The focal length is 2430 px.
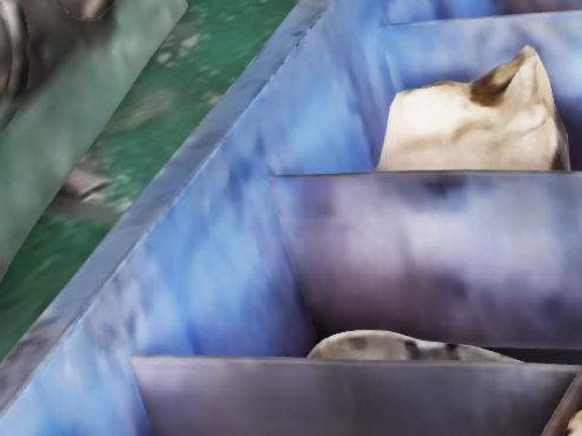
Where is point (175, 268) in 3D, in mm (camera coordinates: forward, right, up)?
(757, -36, -16)

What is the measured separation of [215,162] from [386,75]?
0.428 ft

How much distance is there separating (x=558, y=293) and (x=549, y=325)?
0.046 feet

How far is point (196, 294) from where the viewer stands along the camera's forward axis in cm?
76.8

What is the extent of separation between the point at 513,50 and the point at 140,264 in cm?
19.4

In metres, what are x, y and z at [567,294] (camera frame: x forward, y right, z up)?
(0.786, 0.089, -0.025)

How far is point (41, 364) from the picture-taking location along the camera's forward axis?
2.279 feet

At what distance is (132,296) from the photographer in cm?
73.5

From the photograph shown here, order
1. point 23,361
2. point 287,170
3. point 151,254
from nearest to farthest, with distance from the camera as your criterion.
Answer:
point 23,361 → point 151,254 → point 287,170

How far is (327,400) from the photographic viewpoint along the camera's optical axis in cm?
70.9

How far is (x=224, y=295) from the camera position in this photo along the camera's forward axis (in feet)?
2.568

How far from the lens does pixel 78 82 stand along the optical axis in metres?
1.038

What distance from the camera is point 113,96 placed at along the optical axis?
3.479ft

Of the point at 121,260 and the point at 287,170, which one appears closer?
the point at 121,260

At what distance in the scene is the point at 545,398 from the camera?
0.677 meters

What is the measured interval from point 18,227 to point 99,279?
0.844 feet

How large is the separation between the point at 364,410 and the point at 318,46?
17.9 centimetres

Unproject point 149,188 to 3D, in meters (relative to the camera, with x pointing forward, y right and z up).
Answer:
(0.769, -0.045, 0.009)

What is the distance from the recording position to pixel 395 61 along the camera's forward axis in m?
0.890

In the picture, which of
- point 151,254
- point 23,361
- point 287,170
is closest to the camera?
point 23,361

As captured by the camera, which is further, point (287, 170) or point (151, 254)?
point (287, 170)

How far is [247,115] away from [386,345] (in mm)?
88
